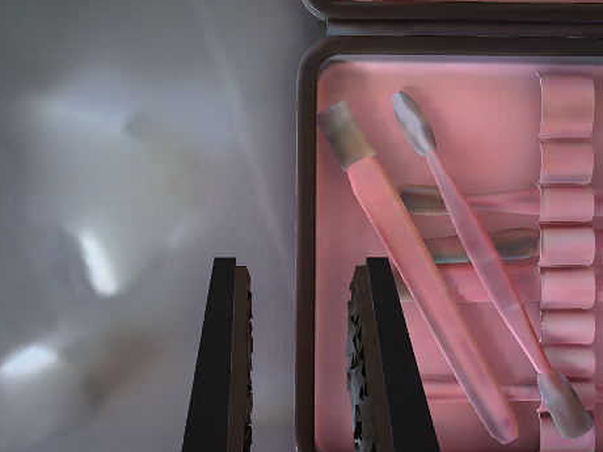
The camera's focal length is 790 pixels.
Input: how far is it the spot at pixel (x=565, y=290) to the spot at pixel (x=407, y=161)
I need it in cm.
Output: approximately 4.6 centimeters
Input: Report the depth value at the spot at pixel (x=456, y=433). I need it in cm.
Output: approximately 18.5 centimeters
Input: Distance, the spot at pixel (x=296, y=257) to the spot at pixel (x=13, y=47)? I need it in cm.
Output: approximately 8.5 centimeters
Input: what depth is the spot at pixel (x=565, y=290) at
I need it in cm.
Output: approximately 18.3 centimeters
